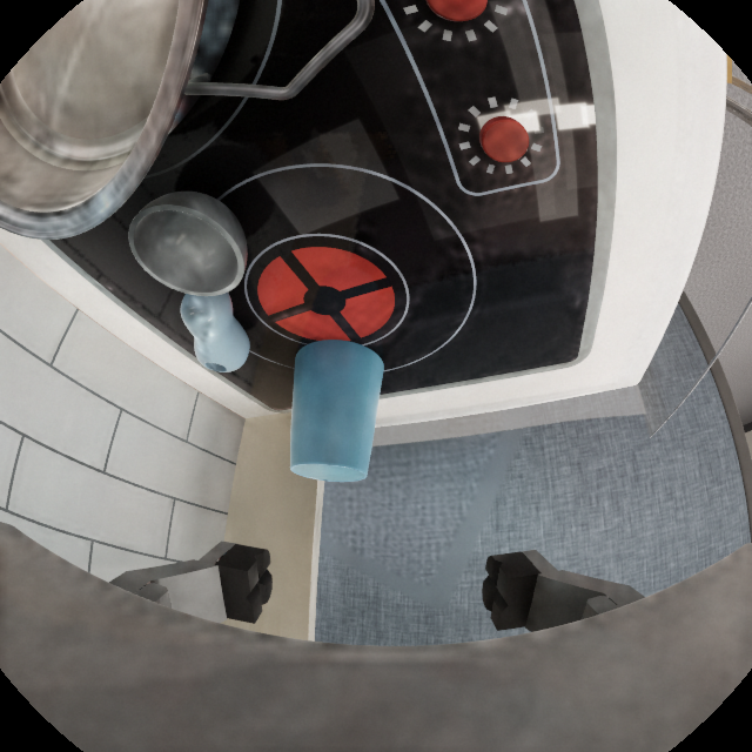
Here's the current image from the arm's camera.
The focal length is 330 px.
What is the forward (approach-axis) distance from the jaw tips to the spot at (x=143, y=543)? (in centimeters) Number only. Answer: 5.0
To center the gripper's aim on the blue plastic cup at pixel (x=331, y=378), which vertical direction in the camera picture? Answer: up
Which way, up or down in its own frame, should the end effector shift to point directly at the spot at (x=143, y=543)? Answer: down
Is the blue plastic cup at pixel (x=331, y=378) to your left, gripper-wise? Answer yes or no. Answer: Yes
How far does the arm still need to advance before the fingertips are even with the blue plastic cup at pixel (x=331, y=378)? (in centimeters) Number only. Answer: 4.1
